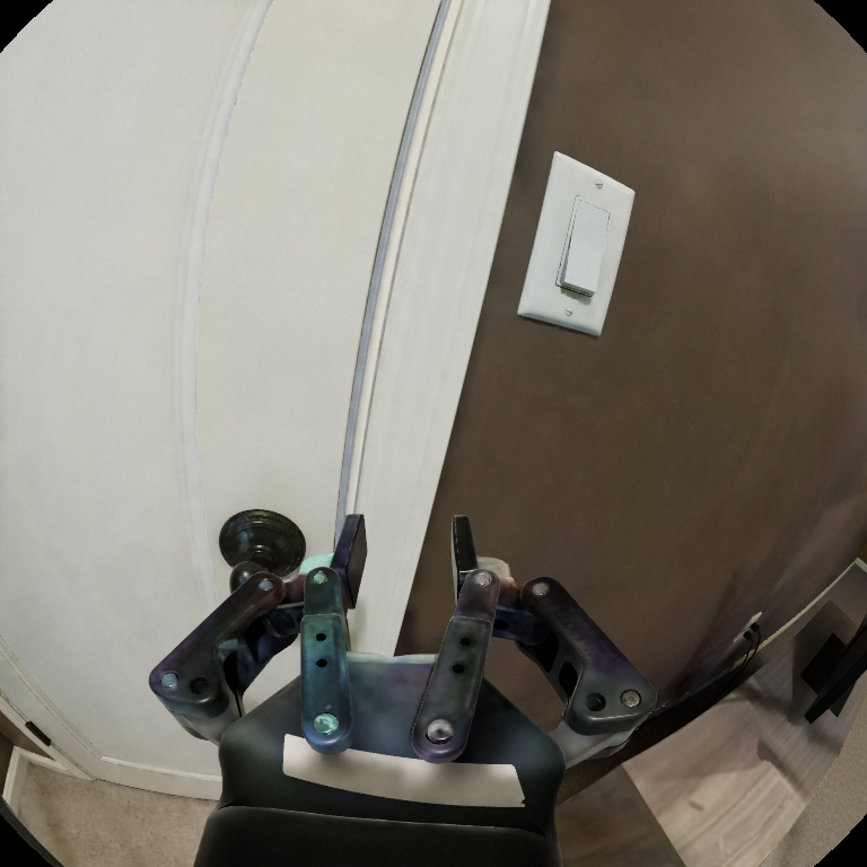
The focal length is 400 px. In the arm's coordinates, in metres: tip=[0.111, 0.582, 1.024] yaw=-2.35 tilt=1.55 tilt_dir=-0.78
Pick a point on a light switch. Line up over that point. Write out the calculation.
Light switch: pixel (592, 238)
Going straight down, the gripper lands at: (340, 841)
Error right in the picture ≈ 0.090 m
Error up in the picture ≈ 0.130 m
Picture right, in the arm's axes = (cos(yaw), sin(yaw)) = (cos(-2.35), sin(-2.35)) = (-0.703, -0.711)
Picture up, in the arm's axes = (-sin(yaw), cos(yaw)) = (0.711, -0.703)
Move = error right * picture right + error up * picture up = 0.090 * (-0.703, -0.711) + 0.130 * (0.711, -0.703) = (0.029, -0.155) m
Goal = tip + move = (0.111, 0.582) + (0.029, -0.155) = (0.140, 0.427) m
Distance to move = sqrt(0.029^2 + (-0.155)^2) = 0.158 m
Already lined up (within 0.02 m)? 0.158 >= 0.02, so no
